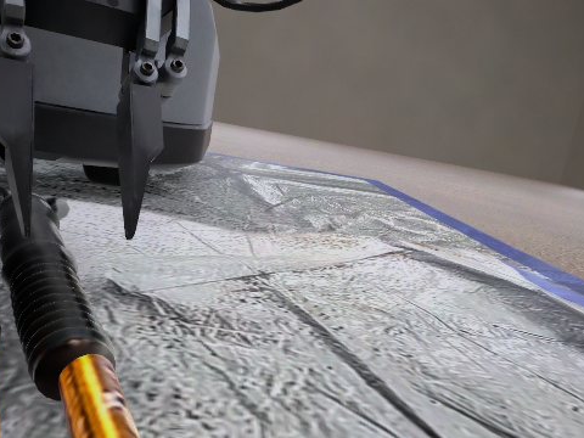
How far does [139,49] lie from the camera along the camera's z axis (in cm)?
19.9

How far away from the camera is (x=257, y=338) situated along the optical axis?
0.27 meters

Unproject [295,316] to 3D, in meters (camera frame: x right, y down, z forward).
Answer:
(0.002, 0.061, 0.304)

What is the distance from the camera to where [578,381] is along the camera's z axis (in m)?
0.28

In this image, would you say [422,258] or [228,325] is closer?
[228,325]

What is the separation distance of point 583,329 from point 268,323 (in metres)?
0.26

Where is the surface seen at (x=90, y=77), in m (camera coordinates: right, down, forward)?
(-0.189, -0.133, 0.472)

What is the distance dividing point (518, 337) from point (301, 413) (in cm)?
20.0

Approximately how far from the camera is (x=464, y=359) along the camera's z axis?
284 mm

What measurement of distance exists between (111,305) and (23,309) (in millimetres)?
63

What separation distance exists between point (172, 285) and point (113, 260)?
0.179 feet

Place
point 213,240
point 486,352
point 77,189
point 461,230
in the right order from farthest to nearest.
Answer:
point 461,230 > point 77,189 > point 213,240 > point 486,352

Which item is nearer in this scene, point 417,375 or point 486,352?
point 417,375

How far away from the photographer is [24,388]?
0.636 feet

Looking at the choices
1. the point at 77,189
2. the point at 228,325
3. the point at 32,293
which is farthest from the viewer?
the point at 77,189

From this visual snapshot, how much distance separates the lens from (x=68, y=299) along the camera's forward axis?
8.49 inches

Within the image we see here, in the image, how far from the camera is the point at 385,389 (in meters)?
0.23

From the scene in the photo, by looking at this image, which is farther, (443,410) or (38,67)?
(38,67)

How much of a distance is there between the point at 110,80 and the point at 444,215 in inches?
23.14

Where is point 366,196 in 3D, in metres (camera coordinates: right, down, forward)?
(0.141, -0.042, 0.913)

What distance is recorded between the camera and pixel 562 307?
0.42 metres

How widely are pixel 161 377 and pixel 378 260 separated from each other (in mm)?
292

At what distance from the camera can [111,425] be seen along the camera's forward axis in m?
0.15
